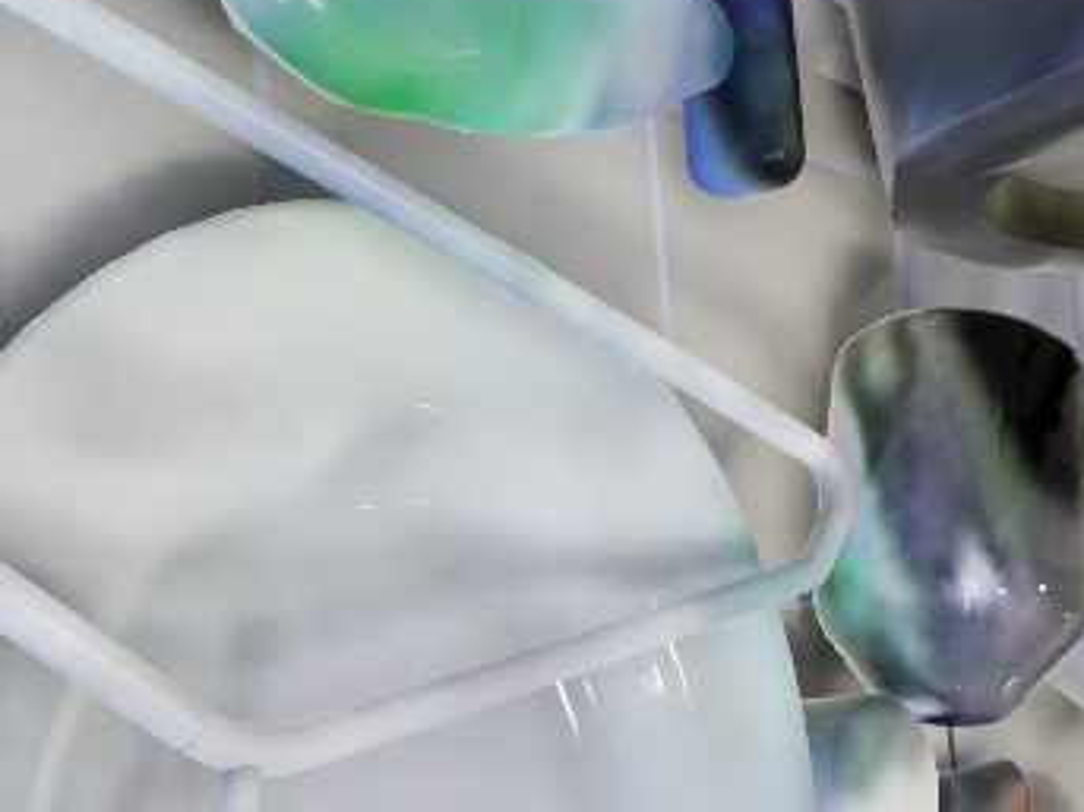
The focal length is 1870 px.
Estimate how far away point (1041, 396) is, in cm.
41.9
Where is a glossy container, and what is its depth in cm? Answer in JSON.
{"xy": [946, 516], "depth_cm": 40.1}
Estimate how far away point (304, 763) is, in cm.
25.4
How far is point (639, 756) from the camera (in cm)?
35.0
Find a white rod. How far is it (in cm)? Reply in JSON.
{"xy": [45, 614], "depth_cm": 22.4}
